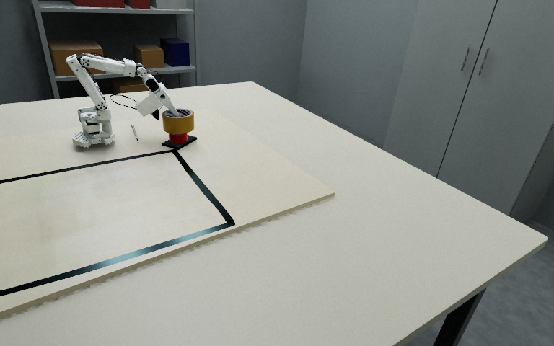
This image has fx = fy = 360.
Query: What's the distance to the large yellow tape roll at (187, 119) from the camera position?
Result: approx. 103.1 cm
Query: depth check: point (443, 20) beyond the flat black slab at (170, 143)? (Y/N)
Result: Y
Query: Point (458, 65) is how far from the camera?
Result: approx. 198.5 cm
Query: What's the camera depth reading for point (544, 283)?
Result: approx. 176.5 cm
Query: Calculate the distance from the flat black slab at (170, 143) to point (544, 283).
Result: approx. 189.3 cm
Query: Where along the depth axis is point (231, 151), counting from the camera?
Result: approx. 107.7 cm
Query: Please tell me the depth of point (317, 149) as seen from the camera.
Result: approx. 116.3 cm
